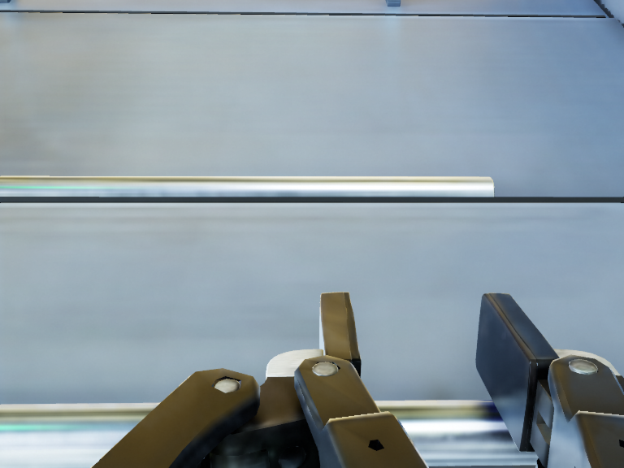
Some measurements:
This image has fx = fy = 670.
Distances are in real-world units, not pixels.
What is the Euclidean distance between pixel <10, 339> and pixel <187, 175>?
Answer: 16.5 cm.
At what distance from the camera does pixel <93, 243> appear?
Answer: 25.3 cm.
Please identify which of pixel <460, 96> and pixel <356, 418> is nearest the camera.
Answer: Pixel <356, 418>.
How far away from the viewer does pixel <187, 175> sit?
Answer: 36.5 cm.
